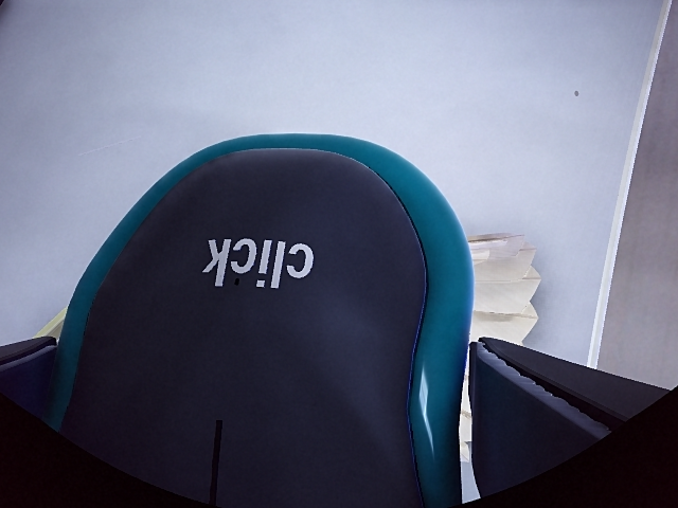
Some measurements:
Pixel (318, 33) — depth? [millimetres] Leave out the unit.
326
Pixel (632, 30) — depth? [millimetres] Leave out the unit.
311
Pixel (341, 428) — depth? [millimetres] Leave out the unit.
100
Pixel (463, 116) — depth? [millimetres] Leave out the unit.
302
